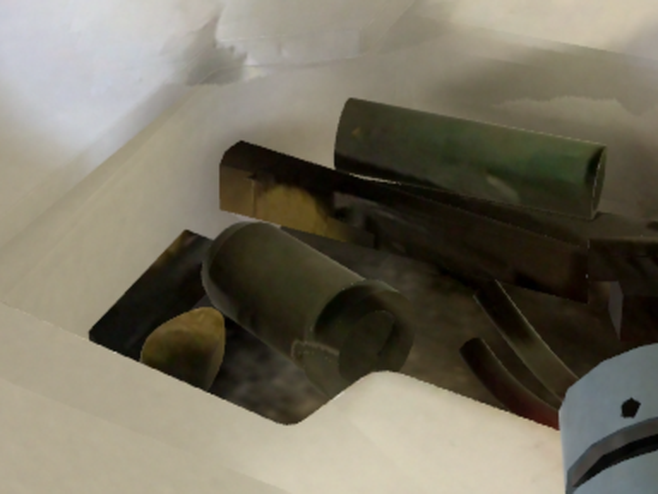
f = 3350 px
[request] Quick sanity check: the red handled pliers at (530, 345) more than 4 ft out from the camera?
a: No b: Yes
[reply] b
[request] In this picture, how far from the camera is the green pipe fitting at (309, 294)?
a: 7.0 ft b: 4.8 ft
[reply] b
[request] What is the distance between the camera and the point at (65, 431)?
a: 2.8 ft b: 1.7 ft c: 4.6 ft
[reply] c
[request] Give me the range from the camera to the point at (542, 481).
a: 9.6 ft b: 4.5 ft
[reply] b
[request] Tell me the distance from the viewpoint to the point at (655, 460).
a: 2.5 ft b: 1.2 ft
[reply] a
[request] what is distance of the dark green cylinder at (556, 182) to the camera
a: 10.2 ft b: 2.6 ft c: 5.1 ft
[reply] c
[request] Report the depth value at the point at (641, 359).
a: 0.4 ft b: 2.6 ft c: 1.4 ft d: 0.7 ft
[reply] b
